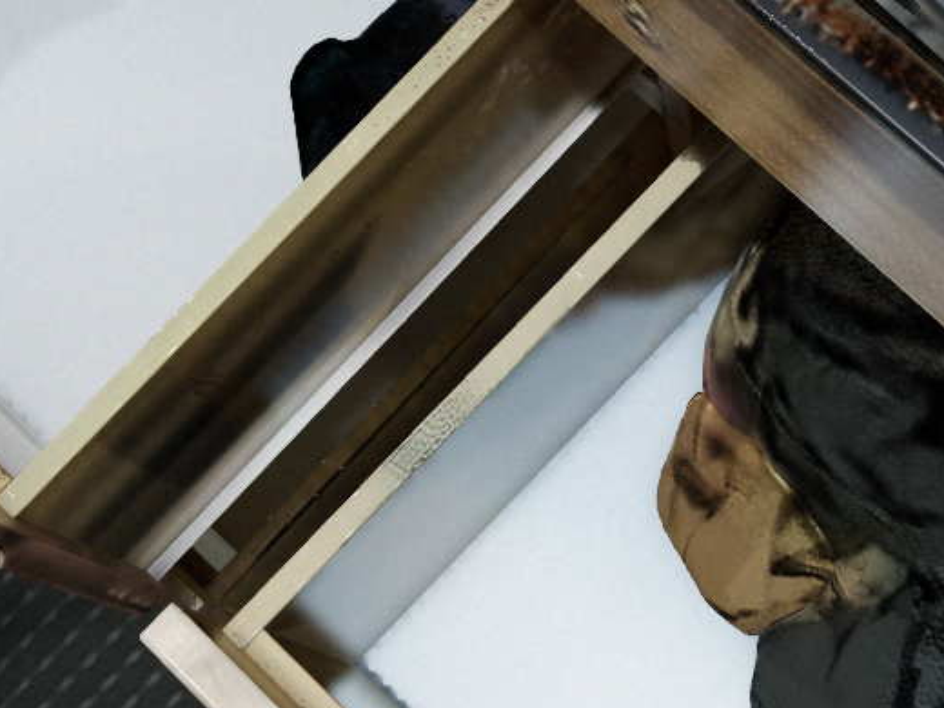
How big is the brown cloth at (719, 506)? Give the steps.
Real size ≈ 10.0 cm
Edges: (671, 445), (800, 611)
Size in the image = sqrt((800 - 671)^2 + (611 - 445)^2) = 210 px
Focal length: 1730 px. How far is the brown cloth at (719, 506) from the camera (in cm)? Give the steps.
Depth = focal length * real size / size in the image = 1730 * 10.0 / 210 = 82.4 cm
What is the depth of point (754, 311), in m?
0.791
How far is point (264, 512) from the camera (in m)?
1.111
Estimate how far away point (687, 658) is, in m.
0.811
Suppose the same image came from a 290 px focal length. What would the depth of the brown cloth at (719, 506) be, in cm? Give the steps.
Depth = focal length * real size / size in the image = 290 * 10.0 / 210 = 13.8 cm
